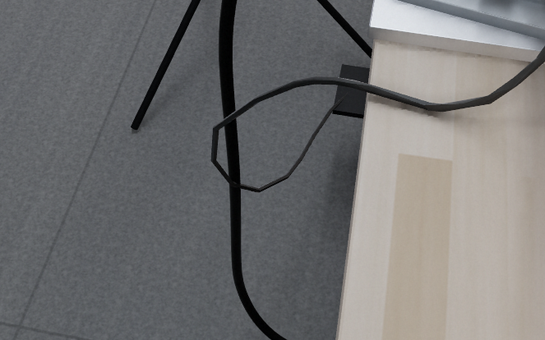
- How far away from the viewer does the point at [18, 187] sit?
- 1.51 metres
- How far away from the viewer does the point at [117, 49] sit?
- 1.72 metres
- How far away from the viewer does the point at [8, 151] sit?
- 1.56 metres
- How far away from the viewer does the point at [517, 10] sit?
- 0.62 metres
